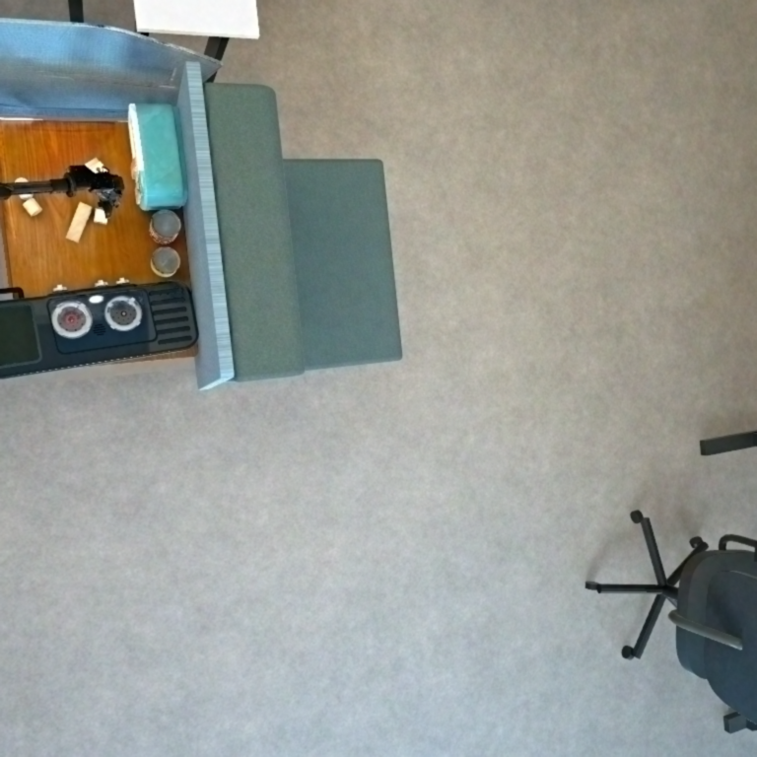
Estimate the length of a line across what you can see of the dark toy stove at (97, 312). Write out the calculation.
Physical span ≈ 18.4 cm
Edge pixels: (96, 285), (99, 363)
Span in pixels = √((99 − 96)² + (363 − 285)²) = 78 px
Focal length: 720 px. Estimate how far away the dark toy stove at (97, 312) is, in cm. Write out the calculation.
Depth = focal length × physical span / span in pixels = 720 × 18.4 / 78 = 169.8 cm
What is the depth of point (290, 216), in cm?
217.8
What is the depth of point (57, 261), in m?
1.700
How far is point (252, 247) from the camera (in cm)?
156.5
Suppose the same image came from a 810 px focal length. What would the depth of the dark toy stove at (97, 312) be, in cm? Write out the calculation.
Depth = focal length × physical span / span in pixels = 810 × 18.4 / 78 = 191.1 cm
